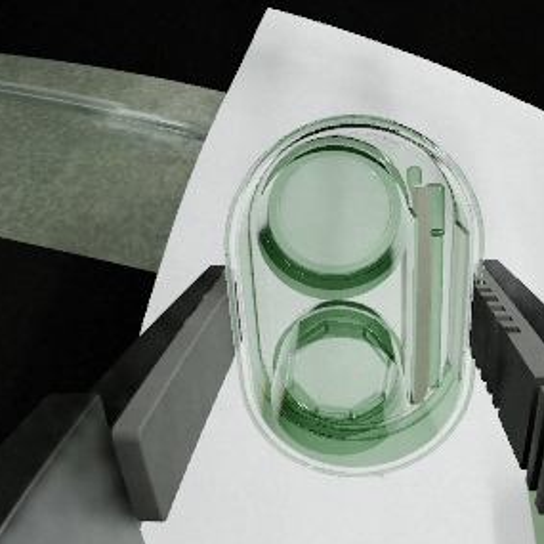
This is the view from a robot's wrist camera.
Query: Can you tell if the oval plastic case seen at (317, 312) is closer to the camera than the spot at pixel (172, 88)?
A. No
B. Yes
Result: B.
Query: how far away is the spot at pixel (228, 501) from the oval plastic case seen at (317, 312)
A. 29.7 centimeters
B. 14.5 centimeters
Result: B.
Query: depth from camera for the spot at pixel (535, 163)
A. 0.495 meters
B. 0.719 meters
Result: A.
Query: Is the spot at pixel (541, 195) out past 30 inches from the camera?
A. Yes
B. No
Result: B.
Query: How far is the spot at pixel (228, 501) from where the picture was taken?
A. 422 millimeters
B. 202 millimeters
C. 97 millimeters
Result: B.
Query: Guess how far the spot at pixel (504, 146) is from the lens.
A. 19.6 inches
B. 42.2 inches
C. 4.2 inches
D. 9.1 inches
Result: A.
